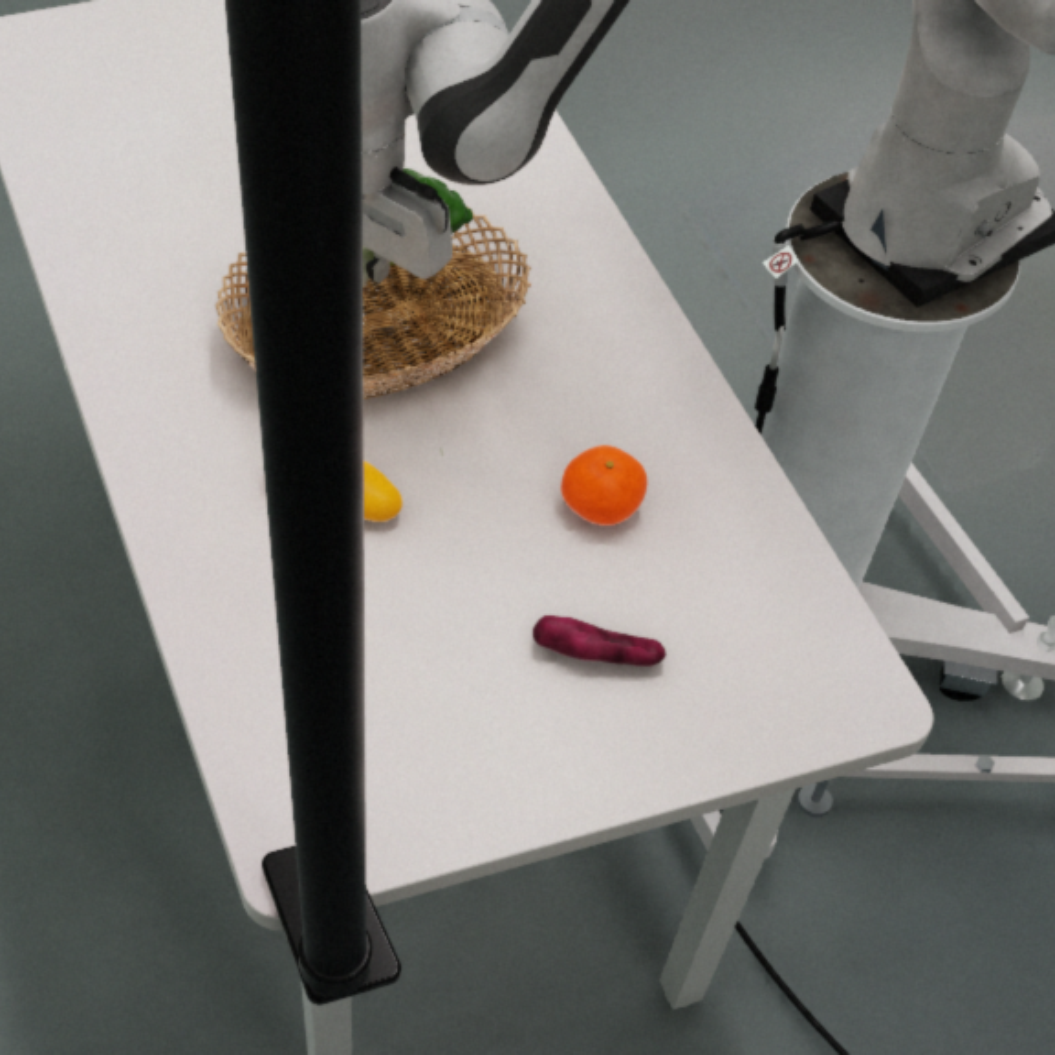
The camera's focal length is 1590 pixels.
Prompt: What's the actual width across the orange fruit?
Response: 0.07 m

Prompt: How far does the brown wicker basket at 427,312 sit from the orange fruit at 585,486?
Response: 0.29 m

